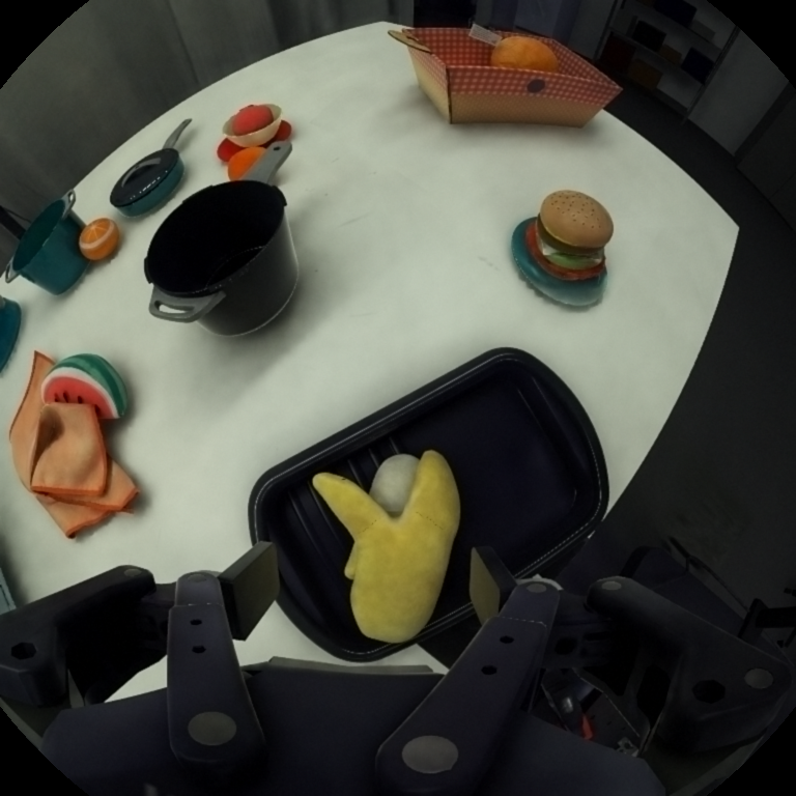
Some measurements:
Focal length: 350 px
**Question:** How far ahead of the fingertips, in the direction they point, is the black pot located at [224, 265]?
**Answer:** 0.153 m

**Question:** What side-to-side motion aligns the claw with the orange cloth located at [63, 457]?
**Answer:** left 0.308 m

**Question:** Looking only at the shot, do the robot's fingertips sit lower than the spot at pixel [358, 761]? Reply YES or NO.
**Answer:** NO

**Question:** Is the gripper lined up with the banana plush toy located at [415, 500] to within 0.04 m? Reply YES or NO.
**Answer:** YES

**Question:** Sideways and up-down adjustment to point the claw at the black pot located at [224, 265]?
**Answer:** left 0.160 m and up 0.207 m

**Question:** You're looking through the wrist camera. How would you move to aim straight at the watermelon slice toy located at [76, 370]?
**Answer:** left 0.284 m and up 0.098 m

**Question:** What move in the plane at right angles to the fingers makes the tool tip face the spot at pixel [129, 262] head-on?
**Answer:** left 0.310 m and up 0.240 m

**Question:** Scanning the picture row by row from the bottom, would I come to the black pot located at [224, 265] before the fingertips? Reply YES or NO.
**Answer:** NO

